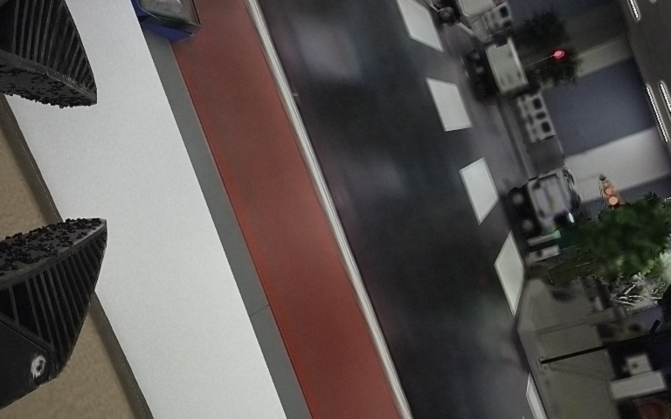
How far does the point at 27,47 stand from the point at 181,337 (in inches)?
14.68

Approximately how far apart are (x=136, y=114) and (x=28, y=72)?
0.398m

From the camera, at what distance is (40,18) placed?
15.6 cm

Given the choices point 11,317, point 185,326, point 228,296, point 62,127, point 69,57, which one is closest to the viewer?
point 11,317

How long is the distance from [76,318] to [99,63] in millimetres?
387

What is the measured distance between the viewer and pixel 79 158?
0.461m

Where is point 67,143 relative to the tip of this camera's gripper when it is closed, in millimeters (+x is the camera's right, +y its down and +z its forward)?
(-102, -29, 254)

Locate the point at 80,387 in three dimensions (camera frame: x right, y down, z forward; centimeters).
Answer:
(-14.2, 9.9, 39.2)

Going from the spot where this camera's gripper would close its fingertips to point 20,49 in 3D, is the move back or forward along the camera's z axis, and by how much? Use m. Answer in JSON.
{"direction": "back", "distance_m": 0.056}

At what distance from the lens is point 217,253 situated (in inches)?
22.75

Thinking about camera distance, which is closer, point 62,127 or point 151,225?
point 62,127

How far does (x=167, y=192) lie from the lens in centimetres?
54.1

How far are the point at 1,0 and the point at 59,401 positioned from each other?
0.947 feet

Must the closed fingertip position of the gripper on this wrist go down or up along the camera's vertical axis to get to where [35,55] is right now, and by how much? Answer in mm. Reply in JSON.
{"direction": "up", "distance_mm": 20}

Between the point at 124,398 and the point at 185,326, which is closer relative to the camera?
the point at 124,398

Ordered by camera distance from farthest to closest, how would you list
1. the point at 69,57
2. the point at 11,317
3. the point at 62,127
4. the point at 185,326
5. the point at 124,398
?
the point at 185,326
the point at 62,127
the point at 124,398
the point at 69,57
the point at 11,317

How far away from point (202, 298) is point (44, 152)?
16.5cm

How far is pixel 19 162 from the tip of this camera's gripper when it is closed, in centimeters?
23.2

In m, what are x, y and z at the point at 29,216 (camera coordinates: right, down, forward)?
(-0.173, 0.004, 0.399)

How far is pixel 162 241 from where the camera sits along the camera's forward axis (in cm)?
51.5

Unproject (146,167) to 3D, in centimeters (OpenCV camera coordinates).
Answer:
(-14.1, -3.2, 52.7)

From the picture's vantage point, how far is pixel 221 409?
0.512m

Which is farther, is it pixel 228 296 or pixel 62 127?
pixel 228 296

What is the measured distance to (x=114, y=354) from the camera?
16.73 inches

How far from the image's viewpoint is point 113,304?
1.459 feet

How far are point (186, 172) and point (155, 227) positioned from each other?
77mm

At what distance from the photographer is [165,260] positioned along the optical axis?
20.09 inches
